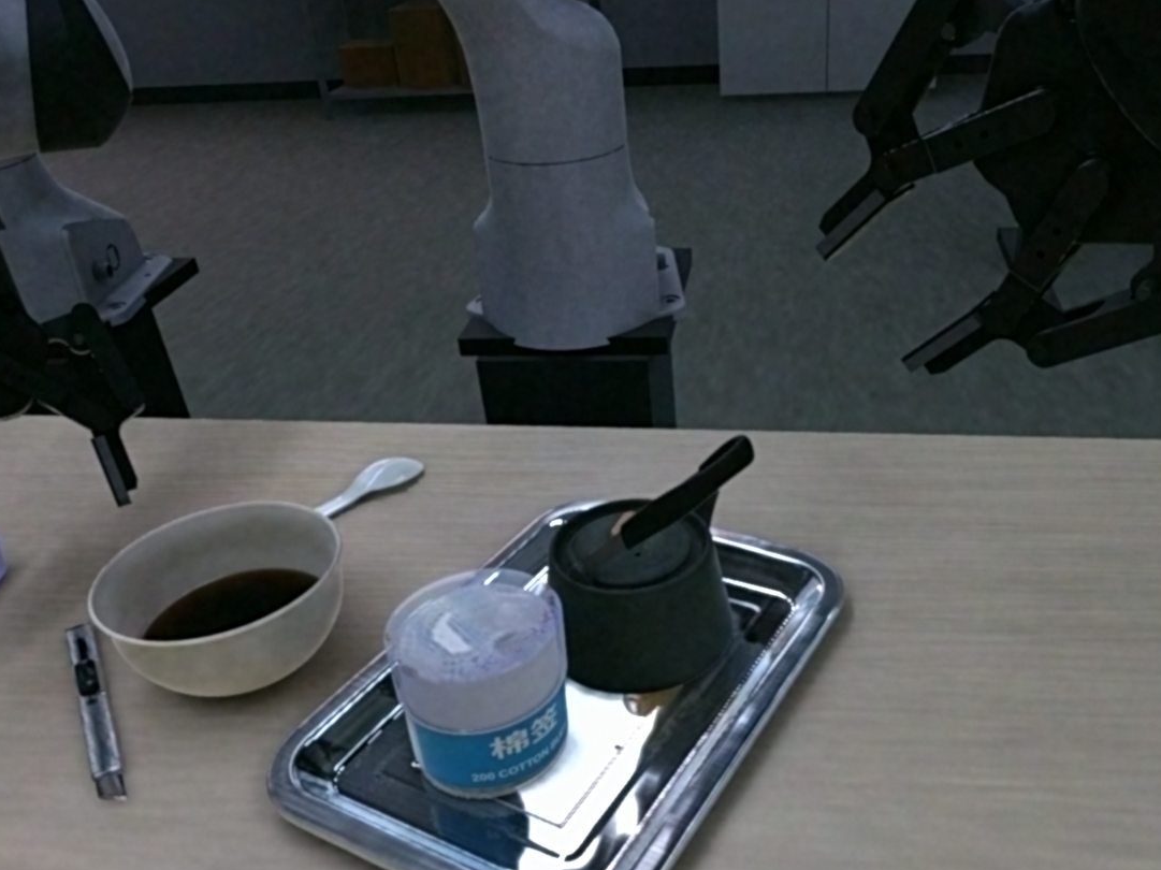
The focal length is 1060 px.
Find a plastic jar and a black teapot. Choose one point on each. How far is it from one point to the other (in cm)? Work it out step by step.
Plastic jar: pixel (453, 765), depth ≈ 44.8 cm
Black teapot: pixel (672, 625), depth ≈ 49.6 cm
Gap across the image ≈ 10.8 cm
Depth gap = 49.6 - 44.8 = 4.8 cm
Straight-line distance = √(gap across the image² + depth gap²) = √(10.8² + 4.8²) = 11.8 cm
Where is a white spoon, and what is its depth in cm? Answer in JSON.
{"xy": [375, 480], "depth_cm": 67.8}
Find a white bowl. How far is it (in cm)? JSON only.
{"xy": [252, 608], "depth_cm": 55.5}
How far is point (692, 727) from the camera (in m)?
0.49
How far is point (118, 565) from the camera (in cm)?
53.6
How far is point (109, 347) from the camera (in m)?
0.55
